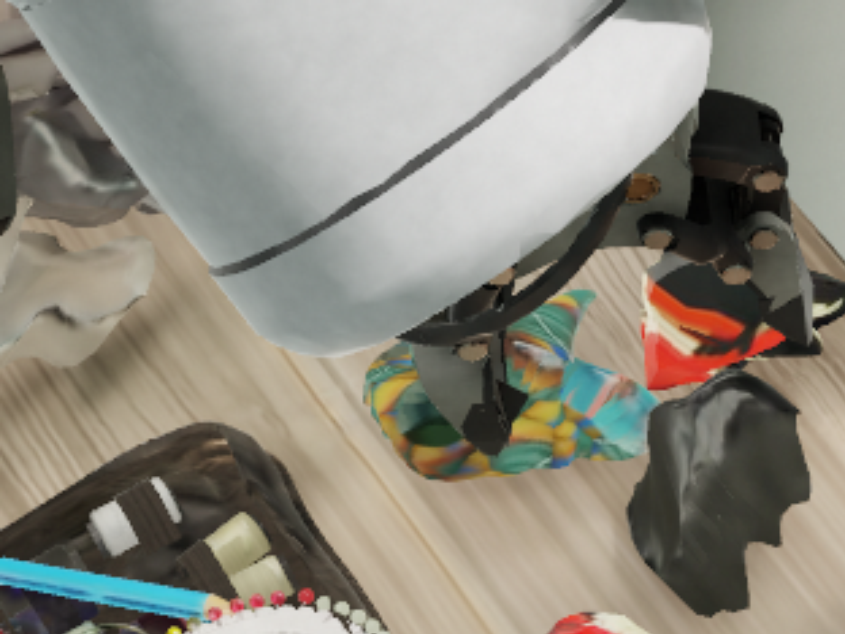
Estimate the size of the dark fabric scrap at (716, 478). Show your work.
Physical size ≈ 6.2 cm
Endpoints: (661, 579), (769, 384)
Apparent size = √((769 - 661)² + (579 - 384)²) = 223 px
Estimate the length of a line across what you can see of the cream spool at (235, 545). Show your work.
Physical size ≈ 1.6 cm
Endpoints: (216, 560), (262, 526)
Apparent size = √((262 - 216)² + (560 - 526)²) = 57 px
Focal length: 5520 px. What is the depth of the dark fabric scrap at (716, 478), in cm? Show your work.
Distance from the camera = focal length · physical size / apparent size = 5520 · 6.2 / 223 = 153.5 cm
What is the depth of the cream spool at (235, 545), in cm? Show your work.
Distance from the camera = focal length · physical size / apparent size = 5520 · 1.6 / 57 = 154.9 cm
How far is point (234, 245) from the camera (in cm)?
96.6
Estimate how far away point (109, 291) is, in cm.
164.4
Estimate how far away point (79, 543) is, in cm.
158.7
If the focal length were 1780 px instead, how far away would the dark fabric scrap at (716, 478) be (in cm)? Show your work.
Distance from the camera = focal length · physical size / apparent size = 1780 · 6.2 / 223 = 49.5 cm
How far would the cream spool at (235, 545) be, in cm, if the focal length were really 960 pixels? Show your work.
Distance from the camera = focal length · physical size / apparent size = 960 · 1.6 / 57 = 26.9 cm
